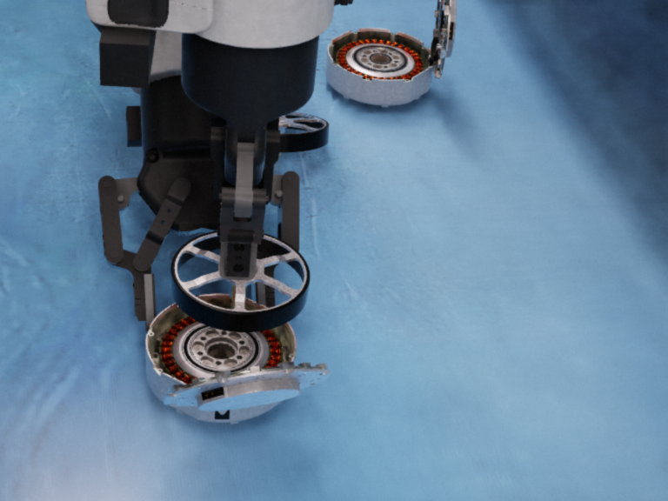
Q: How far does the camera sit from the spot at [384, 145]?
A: 1088 mm.
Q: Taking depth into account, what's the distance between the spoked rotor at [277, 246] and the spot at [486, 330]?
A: 172 mm.
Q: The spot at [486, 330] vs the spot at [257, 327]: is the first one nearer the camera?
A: No.
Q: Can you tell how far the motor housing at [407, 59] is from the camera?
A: 1150 mm.
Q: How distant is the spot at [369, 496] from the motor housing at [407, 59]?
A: 496 mm.
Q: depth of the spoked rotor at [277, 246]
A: 834 mm.
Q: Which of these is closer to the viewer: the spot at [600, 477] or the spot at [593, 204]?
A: The spot at [600, 477].
